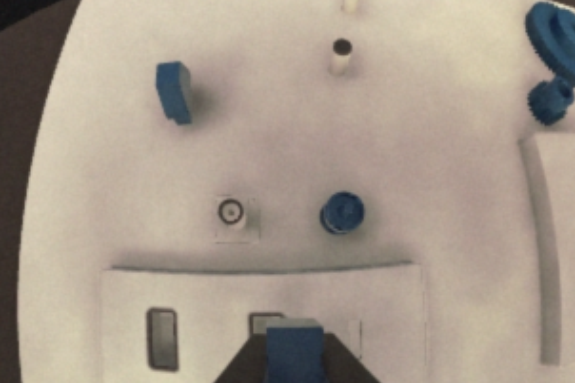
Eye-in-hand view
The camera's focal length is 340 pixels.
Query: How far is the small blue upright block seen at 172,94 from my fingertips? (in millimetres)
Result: 91
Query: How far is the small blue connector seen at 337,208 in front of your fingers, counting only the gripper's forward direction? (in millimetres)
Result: 41
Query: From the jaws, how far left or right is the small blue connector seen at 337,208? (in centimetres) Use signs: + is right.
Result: +2
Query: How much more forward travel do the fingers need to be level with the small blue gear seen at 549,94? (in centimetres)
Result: 7
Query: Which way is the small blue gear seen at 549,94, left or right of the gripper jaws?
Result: right
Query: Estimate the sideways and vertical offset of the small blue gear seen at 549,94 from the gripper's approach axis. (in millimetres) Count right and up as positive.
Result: [+129, +66]
